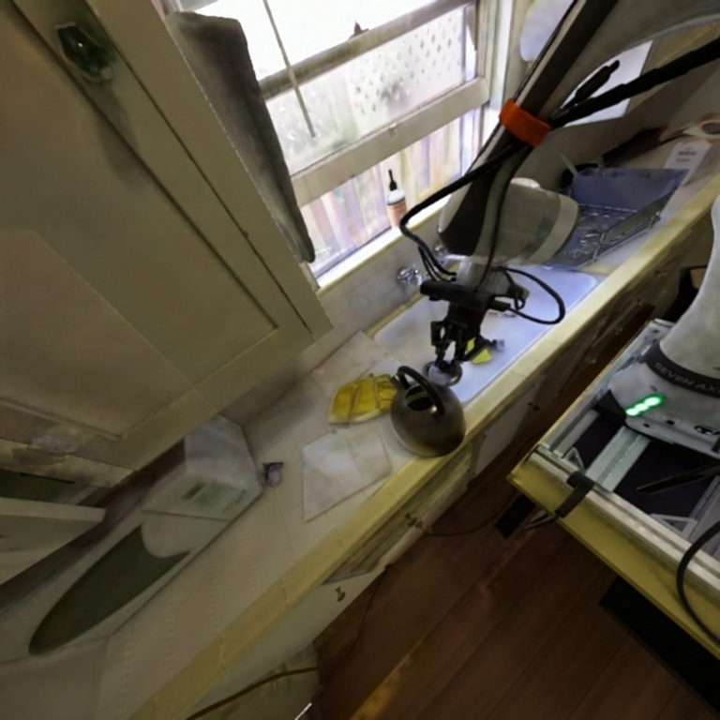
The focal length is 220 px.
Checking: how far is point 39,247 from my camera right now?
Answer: 226 millimetres.
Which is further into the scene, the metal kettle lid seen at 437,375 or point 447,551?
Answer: Point 447,551.
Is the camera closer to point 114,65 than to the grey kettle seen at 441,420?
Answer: Yes.
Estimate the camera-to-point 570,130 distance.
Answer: 1016 millimetres.
